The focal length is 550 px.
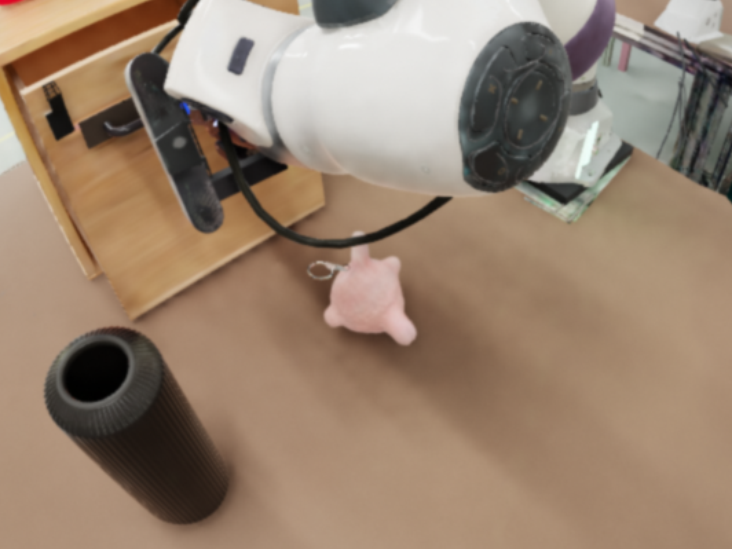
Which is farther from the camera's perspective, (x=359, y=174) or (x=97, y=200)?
(x=97, y=200)

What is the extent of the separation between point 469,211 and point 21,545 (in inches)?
26.62

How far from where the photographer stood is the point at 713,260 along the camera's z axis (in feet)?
2.137

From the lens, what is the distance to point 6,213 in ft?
2.607

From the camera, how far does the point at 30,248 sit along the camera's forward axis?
28.72 inches

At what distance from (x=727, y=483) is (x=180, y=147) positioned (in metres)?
0.577

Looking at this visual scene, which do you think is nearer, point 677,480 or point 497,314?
point 677,480

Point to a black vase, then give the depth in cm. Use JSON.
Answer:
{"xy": [124, 406], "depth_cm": 32.1}

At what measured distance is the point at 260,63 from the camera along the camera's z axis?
0.279 metres

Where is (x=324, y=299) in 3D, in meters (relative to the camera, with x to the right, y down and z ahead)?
(-0.049, 0.029, 0.639)

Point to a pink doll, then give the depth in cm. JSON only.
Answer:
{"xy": [369, 303], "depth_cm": 54.8}

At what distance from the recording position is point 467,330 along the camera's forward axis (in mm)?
599

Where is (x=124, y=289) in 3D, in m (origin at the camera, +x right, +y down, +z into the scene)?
(-0.276, 0.018, 0.587)

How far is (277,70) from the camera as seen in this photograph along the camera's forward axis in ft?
0.881

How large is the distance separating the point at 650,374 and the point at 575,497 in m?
0.172

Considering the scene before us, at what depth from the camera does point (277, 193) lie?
672mm

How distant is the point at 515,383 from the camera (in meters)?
0.550

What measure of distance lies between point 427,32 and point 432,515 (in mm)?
409
